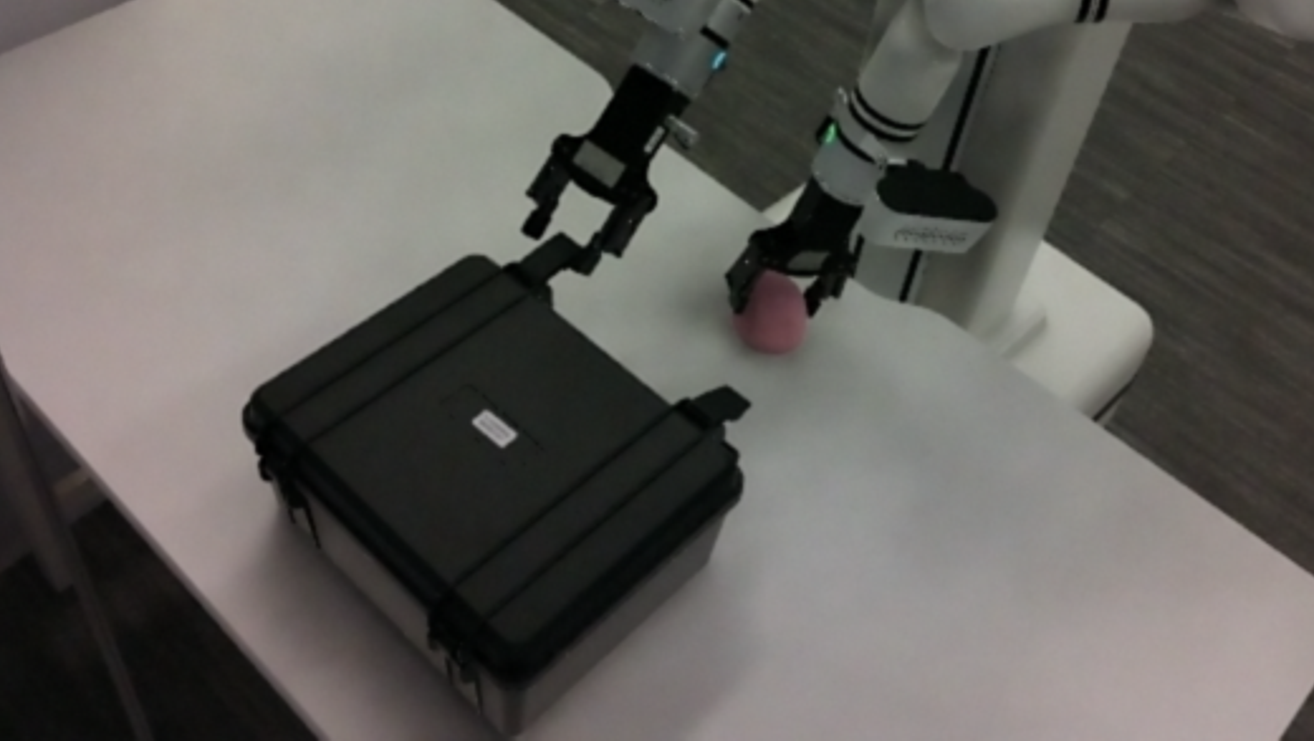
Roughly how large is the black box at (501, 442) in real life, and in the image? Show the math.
Real size ≈ 27.8 cm
Endpoints: (376, 313), (659, 606)
Apparent size = √((659 − 376)² + (606 − 313)²) = 407 px
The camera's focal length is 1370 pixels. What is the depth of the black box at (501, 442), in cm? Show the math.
Distance from the camera = focal length × real size ÷ apparent size = 1370 × 27.8 ÷ 407 = 93.6 cm
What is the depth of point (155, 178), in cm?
120.5
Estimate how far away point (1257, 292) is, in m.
2.303
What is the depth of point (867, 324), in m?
1.168
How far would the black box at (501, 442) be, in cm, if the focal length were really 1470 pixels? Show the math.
Distance from the camera = focal length × real size ÷ apparent size = 1470 × 27.8 ÷ 407 = 100.4 cm
